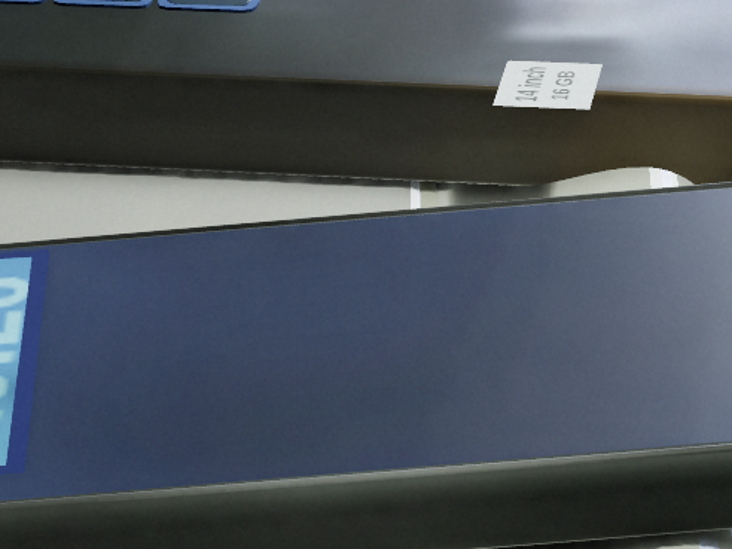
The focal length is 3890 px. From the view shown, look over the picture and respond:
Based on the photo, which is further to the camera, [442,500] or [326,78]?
[326,78]

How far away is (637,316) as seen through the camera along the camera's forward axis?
0.580 meters

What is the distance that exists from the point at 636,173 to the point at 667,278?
61mm

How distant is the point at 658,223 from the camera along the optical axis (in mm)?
603

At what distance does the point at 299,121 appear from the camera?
656mm

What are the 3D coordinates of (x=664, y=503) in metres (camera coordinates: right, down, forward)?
(0.042, 0.032, 0.548)

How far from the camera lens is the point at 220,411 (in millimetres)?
568

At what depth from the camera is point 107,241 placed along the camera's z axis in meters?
0.615

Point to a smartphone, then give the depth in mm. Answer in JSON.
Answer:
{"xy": [497, 317], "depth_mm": 583}

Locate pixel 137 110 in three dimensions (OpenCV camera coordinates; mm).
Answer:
(-39, -28, 661)

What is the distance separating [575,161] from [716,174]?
0.078ft

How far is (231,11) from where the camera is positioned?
673mm

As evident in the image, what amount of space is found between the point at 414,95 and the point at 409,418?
102 mm

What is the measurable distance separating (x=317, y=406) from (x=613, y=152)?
0.103 metres

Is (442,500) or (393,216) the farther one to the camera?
(393,216)

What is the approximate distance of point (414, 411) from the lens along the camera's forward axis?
1.847 feet

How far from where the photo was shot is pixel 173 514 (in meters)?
0.549

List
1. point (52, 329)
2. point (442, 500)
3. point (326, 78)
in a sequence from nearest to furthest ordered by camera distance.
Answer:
1. point (442, 500)
2. point (52, 329)
3. point (326, 78)
